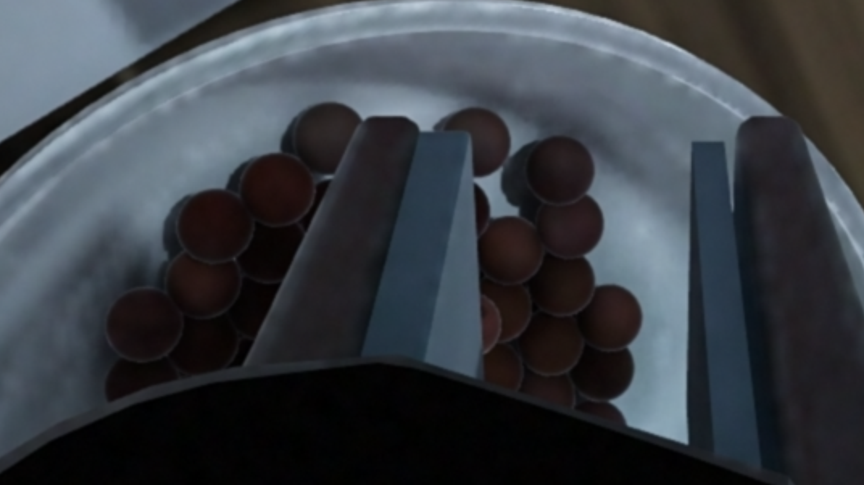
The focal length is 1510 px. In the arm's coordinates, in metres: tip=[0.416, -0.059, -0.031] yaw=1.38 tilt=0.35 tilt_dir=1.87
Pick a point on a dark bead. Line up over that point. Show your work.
Dark bead: at (568, 166)
Where the gripper would land: (412, 30)
Offset right in the image ≈ 0.019 m
Offset up in the image ≈ -0.021 m
Image right, in the arm's axes = (cos(yaw), sin(yaw)) = (cos(1.38), sin(1.38)) = (0.190, 0.982)
Image up, in the arm's axes = (-sin(yaw), cos(yaw)) = (-0.982, 0.190)
Move = offset right × image right + offset up × image up = 0.019 × (0.190, 0.982) + (-0.021) × (-0.982, 0.190) = (0.024, 0.015) m
New position = tip + move = (0.416, -0.059) + (0.024, 0.015) = (0.440, -0.044) m
Length of the move = √(0.024² + 0.015²) = 0.028 m
Already lined up (within 0.02 m)? 0.028 ≥ 0.02, so no
